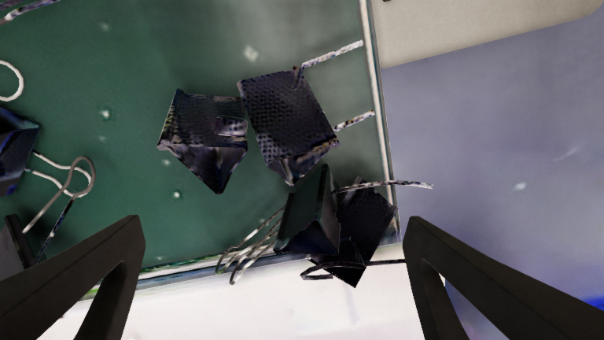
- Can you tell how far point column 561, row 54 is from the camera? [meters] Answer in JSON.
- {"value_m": 0.912}
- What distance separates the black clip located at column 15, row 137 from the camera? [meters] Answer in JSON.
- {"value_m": 0.170}
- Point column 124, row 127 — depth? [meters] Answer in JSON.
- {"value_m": 0.184}
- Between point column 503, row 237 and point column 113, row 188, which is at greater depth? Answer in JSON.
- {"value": "point column 503, row 237"}
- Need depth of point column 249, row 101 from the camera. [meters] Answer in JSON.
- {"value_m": 0.158}
